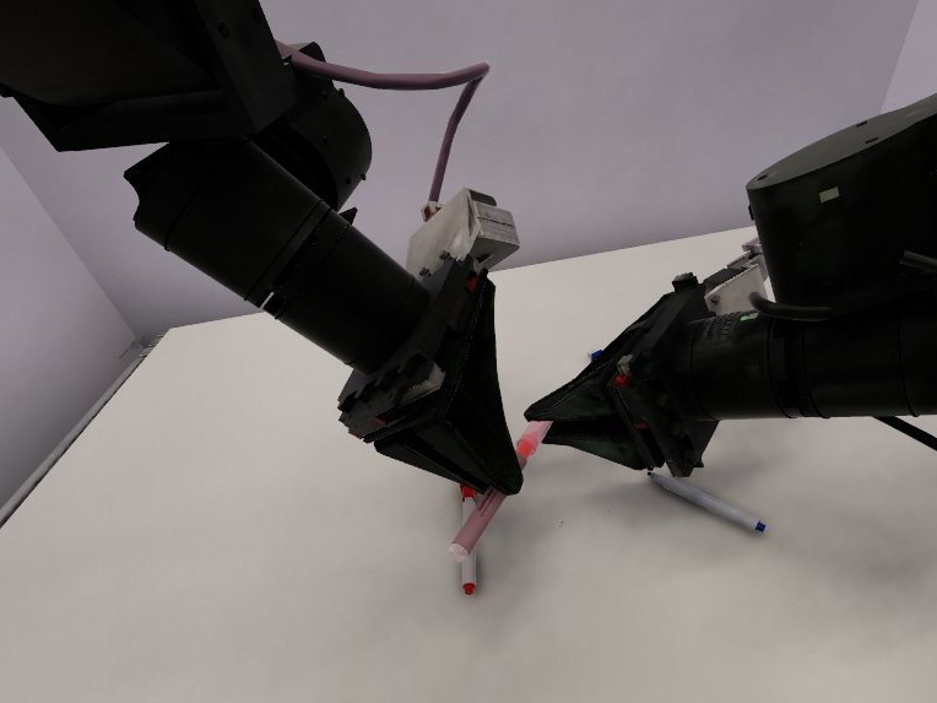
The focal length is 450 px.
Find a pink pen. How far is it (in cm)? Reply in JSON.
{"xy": [458, 553], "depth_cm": 22.5}
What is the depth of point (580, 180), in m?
0.701
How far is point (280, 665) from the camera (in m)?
0.273
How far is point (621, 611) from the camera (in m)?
0.280
